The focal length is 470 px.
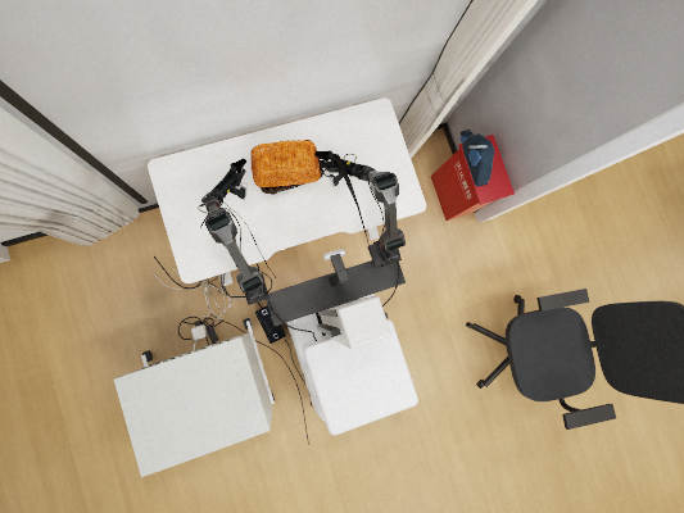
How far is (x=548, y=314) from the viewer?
256.9 cm

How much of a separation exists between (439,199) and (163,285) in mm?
1802

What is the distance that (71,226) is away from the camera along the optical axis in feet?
7.822

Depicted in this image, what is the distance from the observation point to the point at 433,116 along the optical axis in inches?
92.00

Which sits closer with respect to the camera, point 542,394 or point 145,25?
point 145,25

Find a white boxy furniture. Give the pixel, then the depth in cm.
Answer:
(225, 385), 218.1 cm

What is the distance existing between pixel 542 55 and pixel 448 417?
2.073 metres

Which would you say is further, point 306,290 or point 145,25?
point 306,290

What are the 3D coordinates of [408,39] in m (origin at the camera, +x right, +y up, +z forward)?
(0.263, 0.857, 1.853)

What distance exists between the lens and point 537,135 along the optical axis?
2230 millimetres

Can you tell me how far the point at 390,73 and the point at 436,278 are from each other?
1.375 m

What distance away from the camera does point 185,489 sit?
2.684 metres

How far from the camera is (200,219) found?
2.138 m

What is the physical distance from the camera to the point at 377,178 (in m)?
1.785

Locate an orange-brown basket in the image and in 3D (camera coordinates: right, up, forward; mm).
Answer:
(263, 172), at (-334, 358, 2001)

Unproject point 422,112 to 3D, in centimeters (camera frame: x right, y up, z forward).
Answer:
(41.8, 74.6, 243.2)

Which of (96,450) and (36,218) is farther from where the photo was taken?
(96,450)

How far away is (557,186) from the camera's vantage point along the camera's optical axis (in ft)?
7.212

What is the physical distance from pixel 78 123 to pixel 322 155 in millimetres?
934

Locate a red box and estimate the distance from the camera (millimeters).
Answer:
(457, 193), 2769 millimeters
